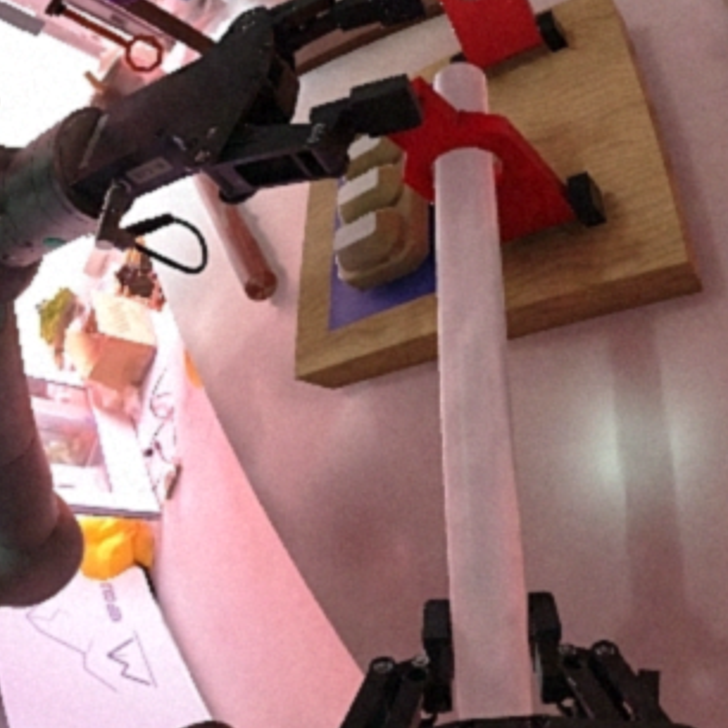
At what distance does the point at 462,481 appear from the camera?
15.3 centimetres

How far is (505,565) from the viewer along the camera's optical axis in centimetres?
14.3

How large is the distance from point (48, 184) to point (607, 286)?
9.65 inches

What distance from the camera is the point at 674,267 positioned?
19.4 cm

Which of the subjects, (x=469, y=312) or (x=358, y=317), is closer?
(x=469, y=312)

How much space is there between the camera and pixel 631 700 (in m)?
0.101

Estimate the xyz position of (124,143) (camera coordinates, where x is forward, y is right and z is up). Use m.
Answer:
(0.199, -0.100, 0.088)

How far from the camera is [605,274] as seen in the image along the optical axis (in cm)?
21.2

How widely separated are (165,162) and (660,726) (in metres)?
0.241

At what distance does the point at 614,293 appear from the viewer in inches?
8.68

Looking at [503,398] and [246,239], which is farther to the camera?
[246,239]

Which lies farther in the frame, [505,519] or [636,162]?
[636,162]

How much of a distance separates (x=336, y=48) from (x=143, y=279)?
132.7 centimetres

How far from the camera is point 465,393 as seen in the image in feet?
0.526

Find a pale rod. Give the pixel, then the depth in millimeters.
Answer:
(465, 298), 170 millimeters

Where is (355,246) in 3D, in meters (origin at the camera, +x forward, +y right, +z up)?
(0.286, -0.006, 0.062)

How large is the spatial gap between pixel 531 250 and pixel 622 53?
0.123m

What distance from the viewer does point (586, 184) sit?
0.690 ft
